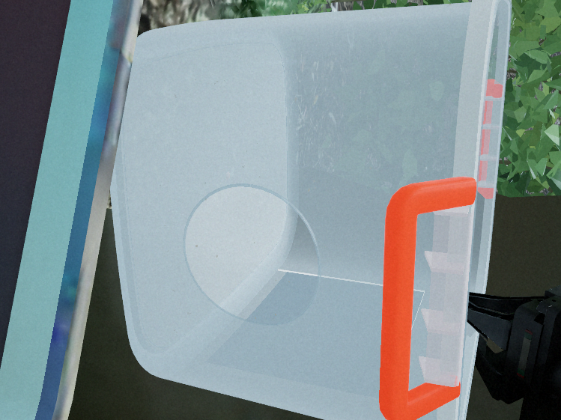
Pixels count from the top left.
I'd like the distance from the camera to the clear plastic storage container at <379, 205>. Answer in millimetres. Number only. 262
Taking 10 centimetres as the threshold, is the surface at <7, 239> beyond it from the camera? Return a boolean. true
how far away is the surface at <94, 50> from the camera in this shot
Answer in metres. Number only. 0.241
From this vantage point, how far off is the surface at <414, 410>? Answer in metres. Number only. 0.247
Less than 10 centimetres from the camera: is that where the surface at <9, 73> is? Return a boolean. false
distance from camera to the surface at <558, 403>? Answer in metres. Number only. 0.397
